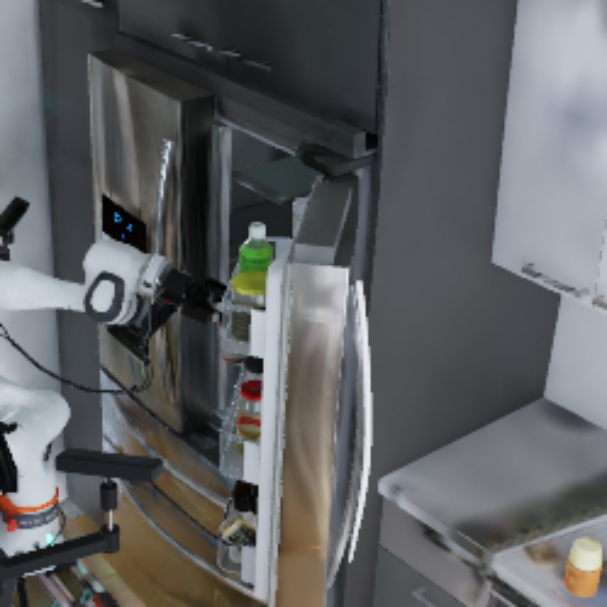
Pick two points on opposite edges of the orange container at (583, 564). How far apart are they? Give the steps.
Physical size: about 13.4 cm
Edge pixels: (578, 596), (589, 537)
Size in the image = sqrt((589 - 578)^2 + (596 - 537)^2) = 60 px
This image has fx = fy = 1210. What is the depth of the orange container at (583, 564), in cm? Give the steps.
Depth = focal length * physical size / size in the image = 1210 * 13.4 / 60 = 270.2 cm
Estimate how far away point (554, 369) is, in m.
3.31
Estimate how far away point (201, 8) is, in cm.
279.5
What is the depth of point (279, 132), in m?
2.67
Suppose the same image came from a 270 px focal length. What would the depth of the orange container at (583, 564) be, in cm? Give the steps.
Depth = focal length * physical size / size in the image = 270 * 13.4 / 60 = 60.3 cm
